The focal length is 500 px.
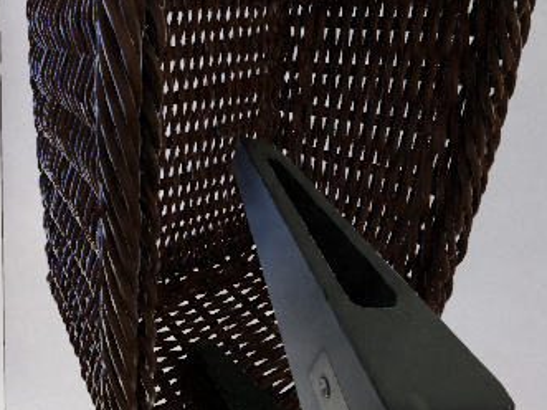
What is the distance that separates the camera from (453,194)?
277mm

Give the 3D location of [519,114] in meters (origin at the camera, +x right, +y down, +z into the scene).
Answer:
(0.177, -0.075, 0.537)

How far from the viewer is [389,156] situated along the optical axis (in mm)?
286

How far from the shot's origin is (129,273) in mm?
131

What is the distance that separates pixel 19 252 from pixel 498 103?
71.8cm

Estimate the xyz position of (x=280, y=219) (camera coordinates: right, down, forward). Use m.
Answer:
(-0.001, 0.003, 0.107)

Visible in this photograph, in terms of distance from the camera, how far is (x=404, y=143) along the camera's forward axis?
0.922ft

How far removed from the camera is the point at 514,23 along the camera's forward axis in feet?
0.808

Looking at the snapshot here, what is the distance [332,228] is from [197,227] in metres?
0.182

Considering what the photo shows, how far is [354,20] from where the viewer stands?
0.270m

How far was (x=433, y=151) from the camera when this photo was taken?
27.6cm

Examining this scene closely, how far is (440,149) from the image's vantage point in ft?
0.900

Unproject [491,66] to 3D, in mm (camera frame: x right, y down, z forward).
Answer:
(75, -56, 254)

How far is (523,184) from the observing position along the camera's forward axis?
55.8 cm

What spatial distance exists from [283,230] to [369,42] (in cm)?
18.7
